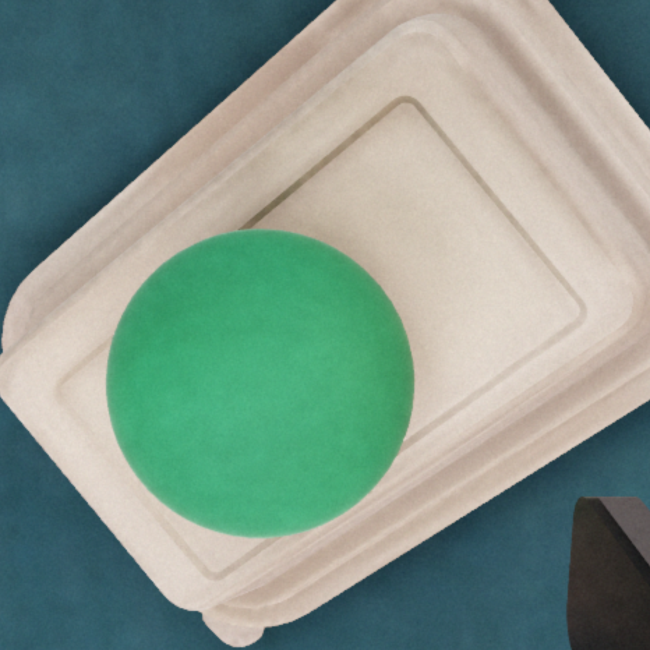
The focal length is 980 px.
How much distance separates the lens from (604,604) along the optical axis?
11.6cm

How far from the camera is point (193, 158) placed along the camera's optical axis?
0.250 m

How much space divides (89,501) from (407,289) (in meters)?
0.098

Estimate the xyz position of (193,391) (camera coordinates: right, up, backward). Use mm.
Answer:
(-23, -12, -169)

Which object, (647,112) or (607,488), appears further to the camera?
(607,488)

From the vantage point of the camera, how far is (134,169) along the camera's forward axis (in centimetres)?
28.2

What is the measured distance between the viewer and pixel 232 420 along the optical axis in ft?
0.553

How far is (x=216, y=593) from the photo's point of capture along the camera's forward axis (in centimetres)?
24.4

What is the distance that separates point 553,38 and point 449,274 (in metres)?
0.062

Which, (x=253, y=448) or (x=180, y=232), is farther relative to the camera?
(x=180, y=232)

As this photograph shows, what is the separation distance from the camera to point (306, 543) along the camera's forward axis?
0.239m

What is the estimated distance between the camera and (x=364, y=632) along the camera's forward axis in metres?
0.306

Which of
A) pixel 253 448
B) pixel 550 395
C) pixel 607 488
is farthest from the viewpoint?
pixel 607 488

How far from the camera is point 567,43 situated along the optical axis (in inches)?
8.89

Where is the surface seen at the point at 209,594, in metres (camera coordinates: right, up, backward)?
(-0.029, -0.068, -0.245)

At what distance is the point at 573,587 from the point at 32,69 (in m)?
0.221

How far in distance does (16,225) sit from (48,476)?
8.2cm
